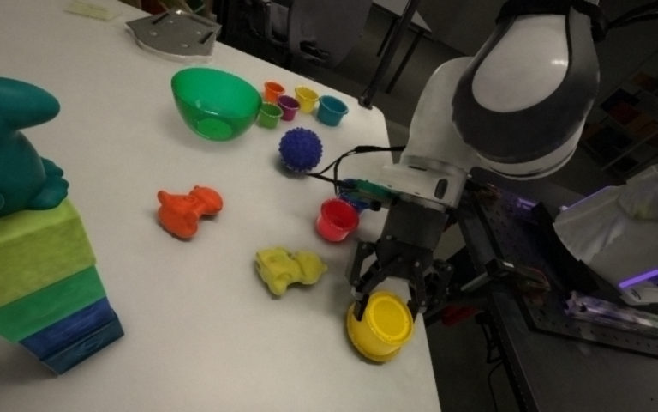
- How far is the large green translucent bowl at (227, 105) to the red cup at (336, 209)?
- 31.6 cm.
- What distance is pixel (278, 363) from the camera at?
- 33.4 cm.
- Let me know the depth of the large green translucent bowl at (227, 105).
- 57.7 cm.
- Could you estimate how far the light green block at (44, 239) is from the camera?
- 14.6 cm.
